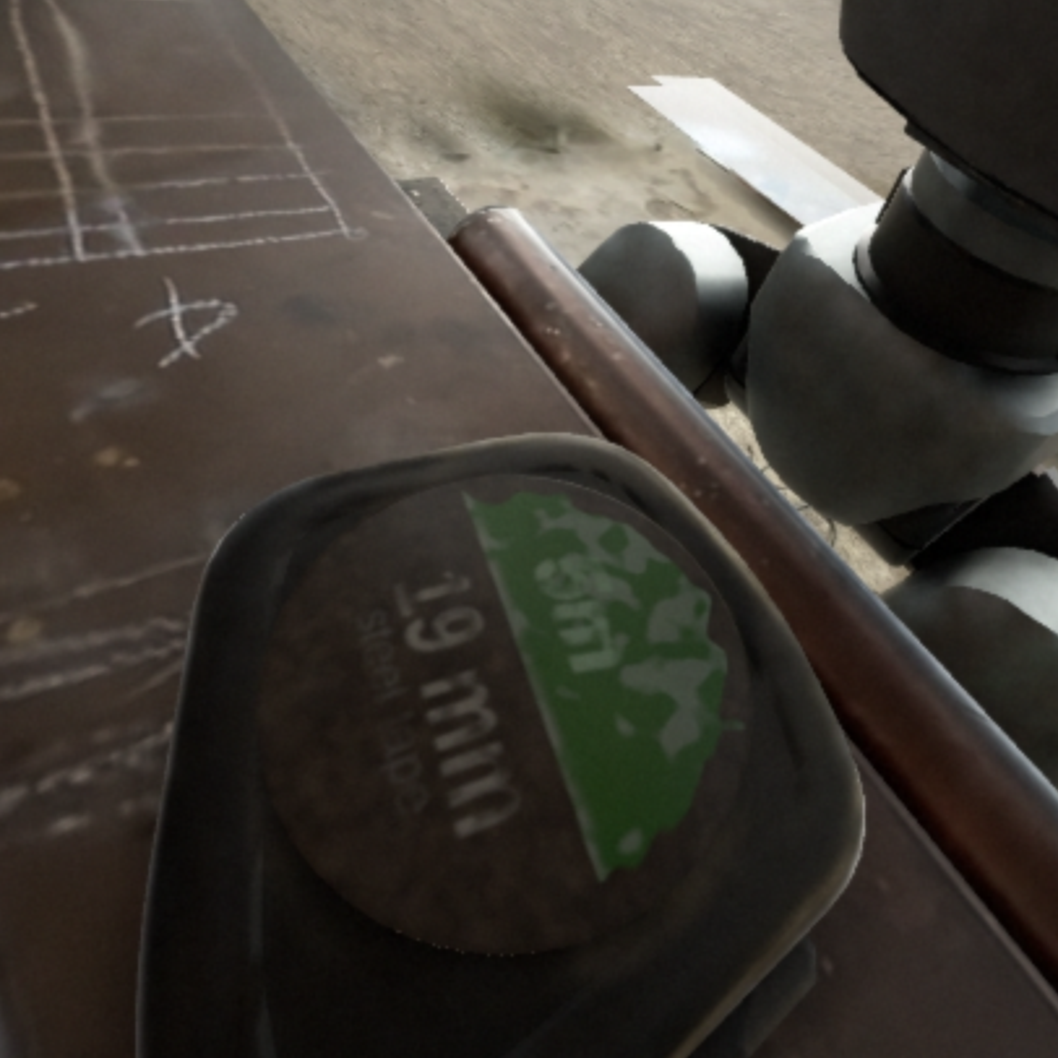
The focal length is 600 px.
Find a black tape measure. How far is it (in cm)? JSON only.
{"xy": [462, 983], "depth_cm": 4.9}
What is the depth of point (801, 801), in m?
0.063
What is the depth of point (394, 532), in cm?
7.2
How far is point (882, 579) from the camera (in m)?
1.147
